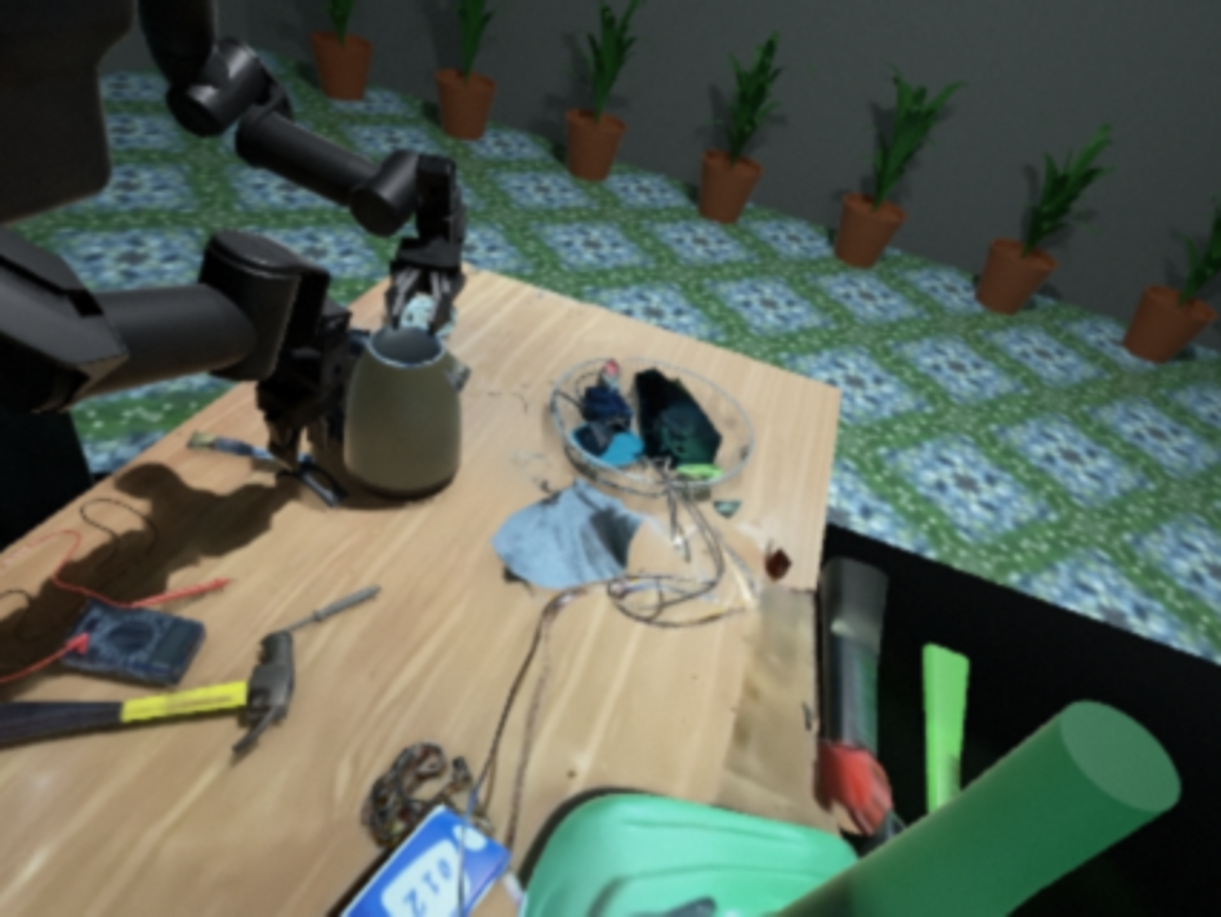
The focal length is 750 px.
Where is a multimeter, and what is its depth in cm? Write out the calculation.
Pixel: (167, 654)
Edge pixels: (68, 628), (197, 654)
Apparent size = √((197 − 68)² + (654 − 628)²) = 132 px
Physical size ≈ 12.3 cm
Depth = focal length × physical size / apparent size = 750 × 12.3 / 132 = 69.9 cm
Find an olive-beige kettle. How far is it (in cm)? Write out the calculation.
Pixel: (419, 402)
Edge pixels: (387, 501), (409, 324)
Apparent size = √((409 − 387)² + (501 − 324)²) = 178 px
Physical size ≈ 22.8 cm
Depth = focal length × physical size / apparent size = 750 × 22.8 / 178 = 96.1 cm
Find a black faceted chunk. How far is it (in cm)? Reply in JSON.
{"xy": [600, 431], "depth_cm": 111.2}
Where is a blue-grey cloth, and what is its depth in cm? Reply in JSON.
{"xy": [531, 543], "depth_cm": 96.9}
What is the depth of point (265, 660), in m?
0.76
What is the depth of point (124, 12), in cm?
70.0
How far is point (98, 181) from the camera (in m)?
0.77
